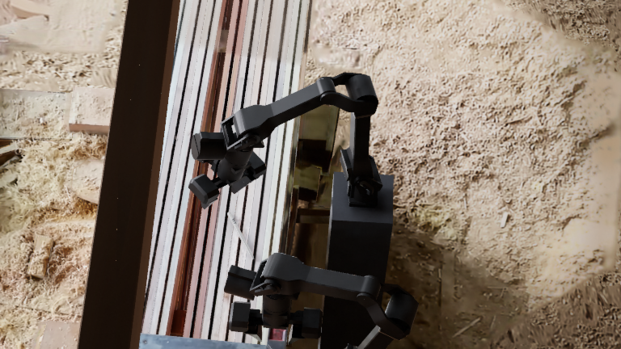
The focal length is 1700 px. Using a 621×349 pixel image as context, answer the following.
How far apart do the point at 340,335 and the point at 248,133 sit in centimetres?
86.7

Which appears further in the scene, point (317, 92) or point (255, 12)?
point (255, 12)

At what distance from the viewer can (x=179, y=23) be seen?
423.1 cm

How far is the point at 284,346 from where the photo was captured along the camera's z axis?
3.661 m

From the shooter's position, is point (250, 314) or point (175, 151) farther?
point (175, 151)

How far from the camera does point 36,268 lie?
401.9 cm

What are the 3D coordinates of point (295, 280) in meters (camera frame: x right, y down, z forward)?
(-0.029, 0.205, 3.278)

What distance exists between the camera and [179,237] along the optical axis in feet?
12.576

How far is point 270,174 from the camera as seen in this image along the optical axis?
12.972 feet

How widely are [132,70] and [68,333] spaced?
84.57 inches

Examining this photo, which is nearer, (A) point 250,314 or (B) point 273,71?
(A) point 250,314

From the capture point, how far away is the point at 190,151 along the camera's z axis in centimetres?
398.4

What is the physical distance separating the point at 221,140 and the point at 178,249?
32.4 centimetres

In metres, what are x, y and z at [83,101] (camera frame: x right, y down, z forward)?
(-0.573, -0.185, 4.298)

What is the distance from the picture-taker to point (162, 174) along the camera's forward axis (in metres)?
3.938

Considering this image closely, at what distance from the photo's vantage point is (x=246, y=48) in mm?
4189

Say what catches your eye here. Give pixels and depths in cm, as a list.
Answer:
- slat (226, 207): 389.0 cm

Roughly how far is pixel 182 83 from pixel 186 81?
0.075ft
